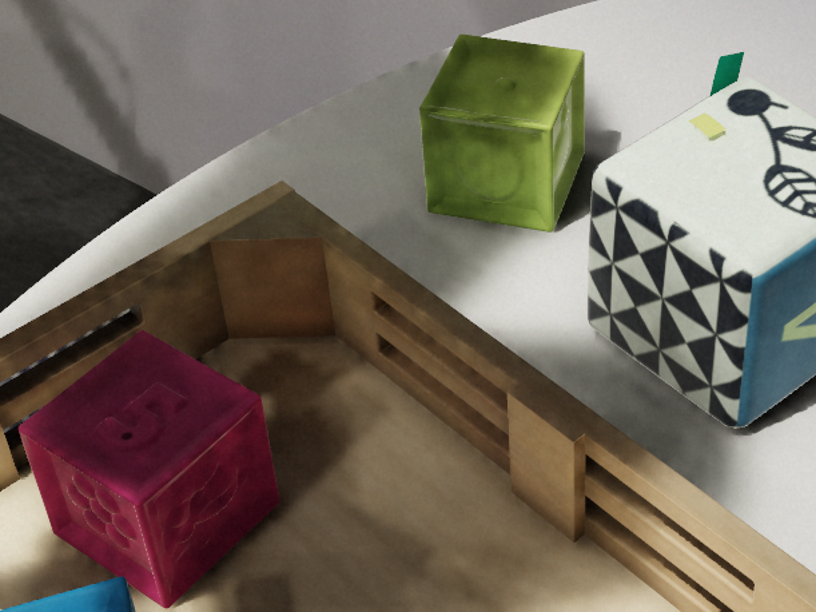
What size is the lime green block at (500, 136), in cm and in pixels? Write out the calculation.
Actual size ≈ 7.5 cm
Opposite edges: (489, 222), (514, 41)
Size in the image = √((514 − 489)² + (222 − 41)²) = 183 px
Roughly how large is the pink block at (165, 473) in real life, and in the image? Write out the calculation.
Actual size ≈ 7.3 cm
Opposite edges: (77, 380), (233, 545)
Size in the image = √((233 − 77)² + (545 − 380)²) = 227 px
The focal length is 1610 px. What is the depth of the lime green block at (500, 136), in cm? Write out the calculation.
Distance = focal length × actual size / size in the image = 1610 × 7.5 / 183 = 66.0 cm
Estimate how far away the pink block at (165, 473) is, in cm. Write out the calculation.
Distance = focal length × actual size / size in the image = 1610 × 7.3 / 227 = 51.8 cm
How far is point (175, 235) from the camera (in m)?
0.652
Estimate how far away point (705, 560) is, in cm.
48.0
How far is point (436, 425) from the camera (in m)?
0.563
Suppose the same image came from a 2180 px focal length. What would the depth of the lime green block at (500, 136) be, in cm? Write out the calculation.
Distance = focal length × actual size / size in the image = 2180 × 7.5 / 183 = 89.3 cm
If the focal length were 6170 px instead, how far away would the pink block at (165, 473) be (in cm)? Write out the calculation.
Distance = focal length × actual size / size in the image = 6170 × 7.3 / 227 = 198.4 cm
